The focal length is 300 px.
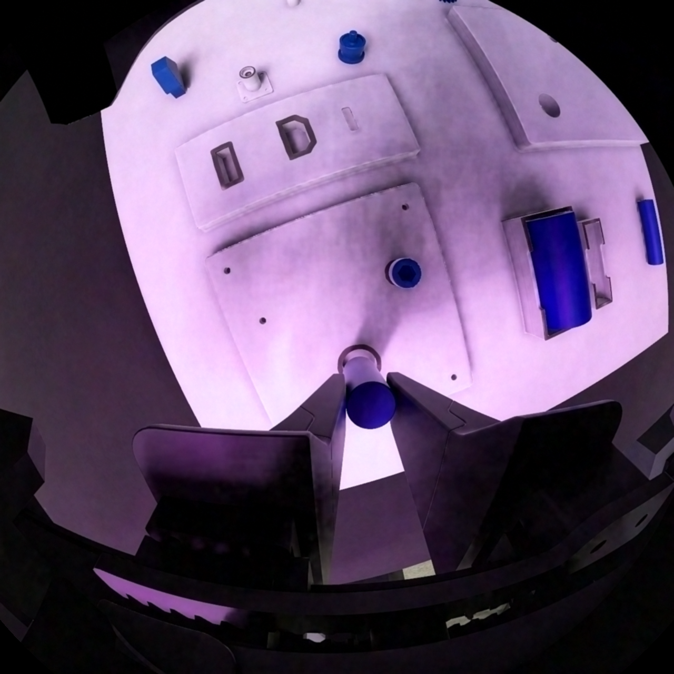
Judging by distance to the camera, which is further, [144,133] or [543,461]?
[144,133]

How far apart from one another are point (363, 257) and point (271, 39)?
5.80 inches

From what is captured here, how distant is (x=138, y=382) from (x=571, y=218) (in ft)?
0.869

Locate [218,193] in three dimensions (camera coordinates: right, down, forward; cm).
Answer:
(-5.7, -7.0, 12.8)

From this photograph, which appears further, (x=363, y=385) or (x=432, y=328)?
(x=432, y=328)

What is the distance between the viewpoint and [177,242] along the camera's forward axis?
0.142 m

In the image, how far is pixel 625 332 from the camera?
15.6cm

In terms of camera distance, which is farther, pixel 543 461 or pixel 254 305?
pixel 254 305

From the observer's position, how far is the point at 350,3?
0.344ft

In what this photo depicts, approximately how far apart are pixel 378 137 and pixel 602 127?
16.1cm

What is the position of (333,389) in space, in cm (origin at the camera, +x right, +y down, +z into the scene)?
(-0.1, 1.6, 9.1)

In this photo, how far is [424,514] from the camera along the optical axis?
7.2 centimetres

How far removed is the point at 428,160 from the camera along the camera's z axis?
0.133 m

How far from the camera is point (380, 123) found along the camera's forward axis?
0.121 metres

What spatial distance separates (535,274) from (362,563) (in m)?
0.251

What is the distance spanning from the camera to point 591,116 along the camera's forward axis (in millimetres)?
108

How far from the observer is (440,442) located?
2.53 inches
